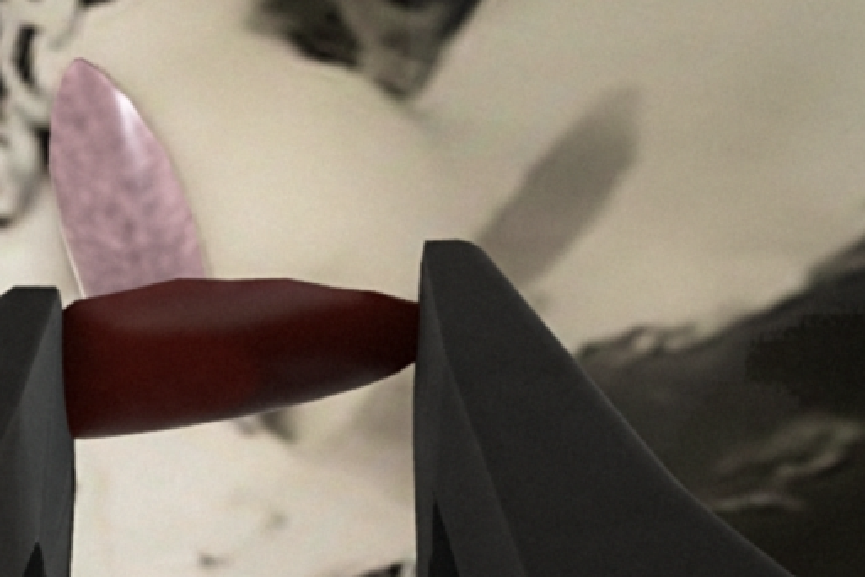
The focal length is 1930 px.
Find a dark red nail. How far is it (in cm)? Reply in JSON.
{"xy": [230, 336], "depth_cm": 10.8}
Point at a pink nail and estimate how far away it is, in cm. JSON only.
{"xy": [122, 164], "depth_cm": 14.5}
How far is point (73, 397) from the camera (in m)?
0.110
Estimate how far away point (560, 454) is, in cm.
7.8
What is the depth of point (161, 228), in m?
0.148
